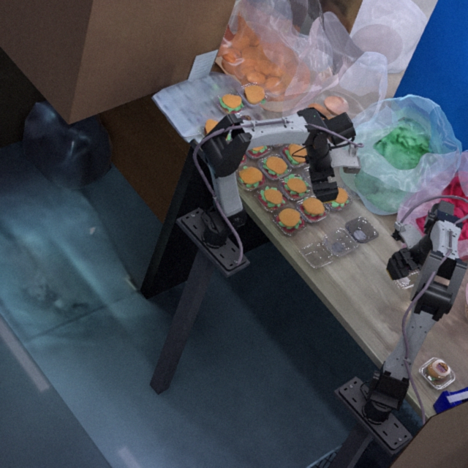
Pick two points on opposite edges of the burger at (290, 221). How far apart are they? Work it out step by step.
Real size ≈ 6.5 cm
Edges: (283, 210), (296, 229)
Size in pixels = √((296 − 283)² + (229 − 210)²) = 23 px
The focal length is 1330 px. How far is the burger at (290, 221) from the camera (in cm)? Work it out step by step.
Distance from the camera = focal length × real size / size in pixels = 1330 × 6.5 / 23 = 375.9 cm
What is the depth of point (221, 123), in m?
3.139
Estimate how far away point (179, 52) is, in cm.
365.6
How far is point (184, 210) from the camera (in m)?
3.909
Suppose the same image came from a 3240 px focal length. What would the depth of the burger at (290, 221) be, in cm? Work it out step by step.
Distance from the camera = focal length × real size / size in pixels = 3240 × 6.5 / 23 = 915.7 cm
